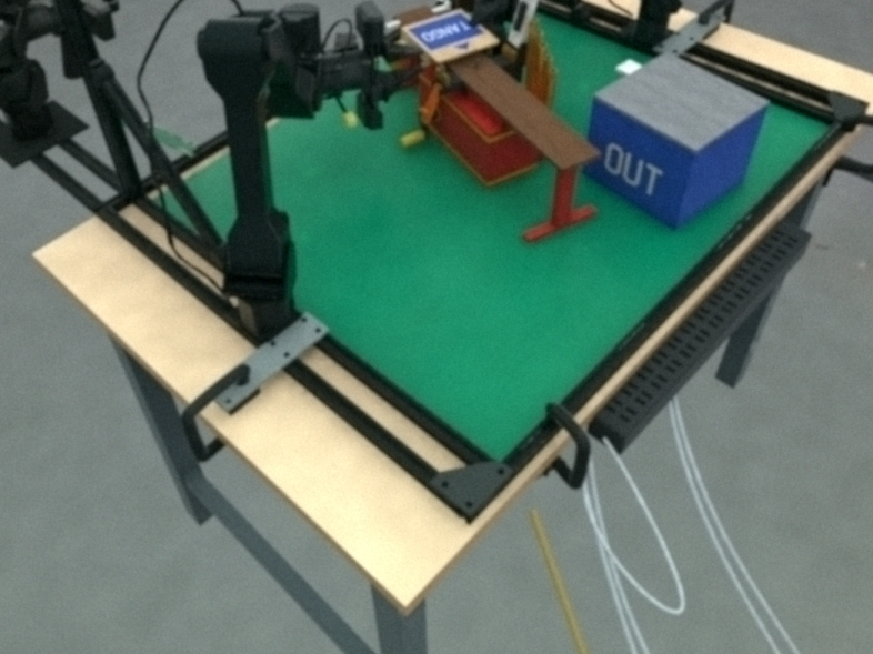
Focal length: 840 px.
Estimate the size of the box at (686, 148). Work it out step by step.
True size ~ 25.8 cm
Opposite edges: (592, 104), (745, 177)
Size in the image = sqrt((745 - 592)**2 + (177 - 104)**2) = 170 px
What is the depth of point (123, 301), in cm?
120.0
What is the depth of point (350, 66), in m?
1.22
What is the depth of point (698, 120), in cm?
115.2
